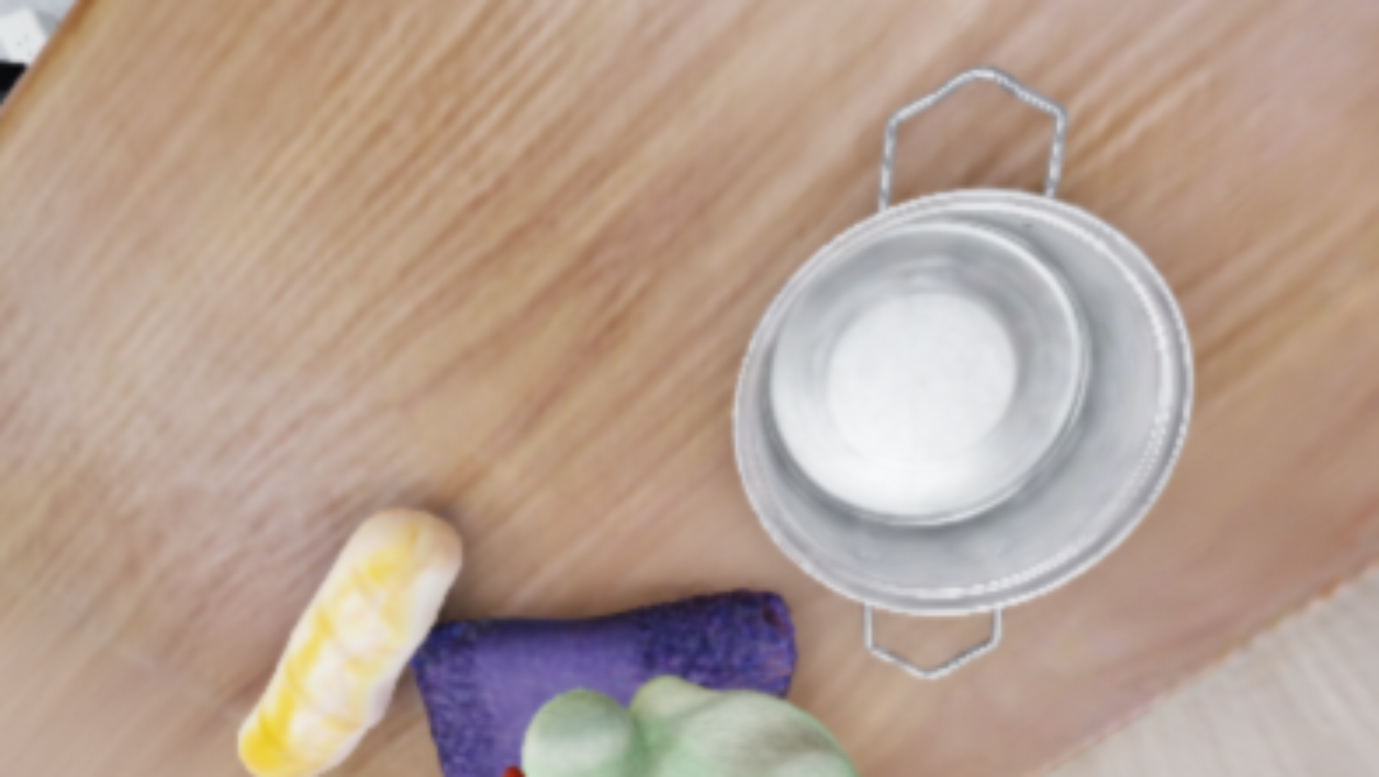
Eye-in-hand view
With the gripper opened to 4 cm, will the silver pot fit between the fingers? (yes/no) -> no
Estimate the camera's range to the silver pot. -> 17.9 cm
